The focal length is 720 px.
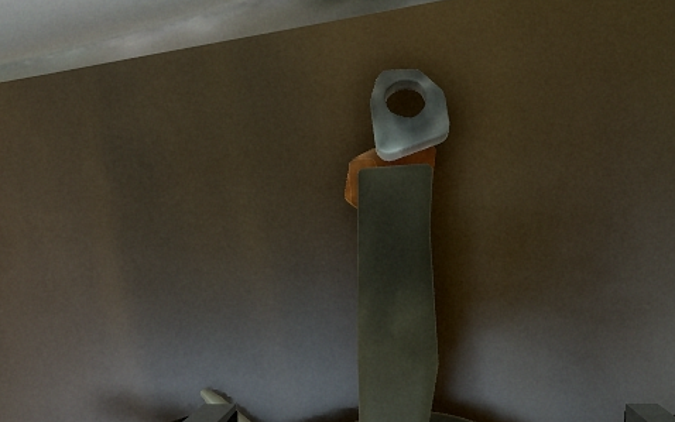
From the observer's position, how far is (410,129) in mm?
214

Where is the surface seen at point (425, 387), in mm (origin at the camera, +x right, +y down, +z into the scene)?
(25, 49, 195)

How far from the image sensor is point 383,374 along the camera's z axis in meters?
0.197

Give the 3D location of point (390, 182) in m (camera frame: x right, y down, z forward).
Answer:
(0.016, -0.008, 0.209)

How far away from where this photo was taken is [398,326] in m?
0.199

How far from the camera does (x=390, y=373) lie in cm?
19.7

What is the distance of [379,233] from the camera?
8.11 inches

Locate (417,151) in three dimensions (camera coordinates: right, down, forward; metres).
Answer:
(0.025, -0.018, 0.223)

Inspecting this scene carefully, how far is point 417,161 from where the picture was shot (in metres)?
0.222

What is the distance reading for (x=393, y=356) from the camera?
0.198m

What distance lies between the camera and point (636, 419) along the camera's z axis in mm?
122

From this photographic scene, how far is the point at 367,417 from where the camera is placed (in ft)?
0.640
